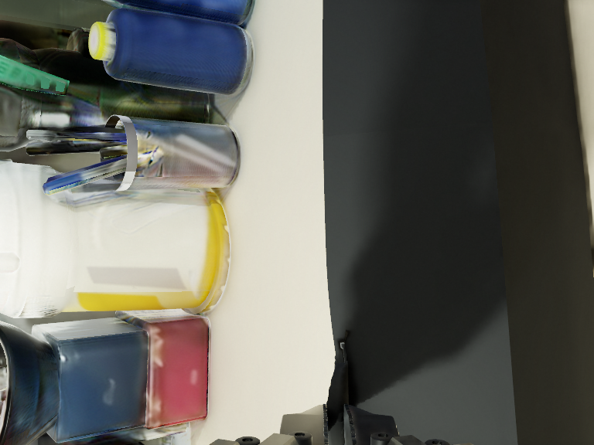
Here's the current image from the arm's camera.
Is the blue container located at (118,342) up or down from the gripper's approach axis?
To aim directly at the blue container located at (118,342), the end effector must shift, in its own frame, down.

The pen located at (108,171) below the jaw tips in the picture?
No.

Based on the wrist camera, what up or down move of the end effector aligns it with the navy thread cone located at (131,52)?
The vertical component of the navy thread cone located at (131,52)'s offset from the gripper axis, in the wrist image, is 18cm up.

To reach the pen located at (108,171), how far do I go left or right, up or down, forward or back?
Relative to the jaws and in their own frame, the pen located at (108,171) is 15cm left, 10cm up and 24cm forward.

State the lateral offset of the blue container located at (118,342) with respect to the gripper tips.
Centering the tool tip on the blue container located at (118,342) calls for a sideways translation of 16cm left.

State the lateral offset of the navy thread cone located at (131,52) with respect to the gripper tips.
The side offset from the fingertips to the navy thread cone located at (131,52) works out to 13cm left.

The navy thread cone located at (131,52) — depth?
By my estimate, the navy thread cone located at (131,52) is 45cm from the camera.

